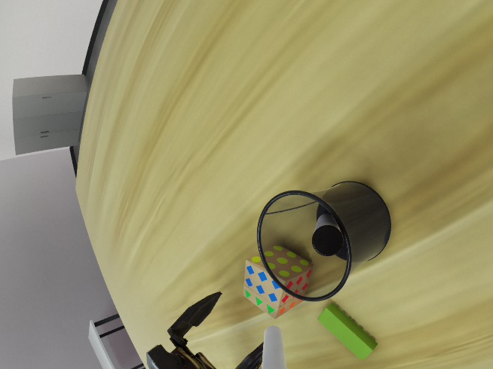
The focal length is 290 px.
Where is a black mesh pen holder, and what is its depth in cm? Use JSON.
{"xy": [321, 279], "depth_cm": 24.8}
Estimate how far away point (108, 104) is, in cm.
67.6
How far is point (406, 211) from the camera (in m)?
0.241
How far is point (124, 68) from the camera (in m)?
0.567
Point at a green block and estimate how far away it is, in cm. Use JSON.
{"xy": [356, 335], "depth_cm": 29.0}
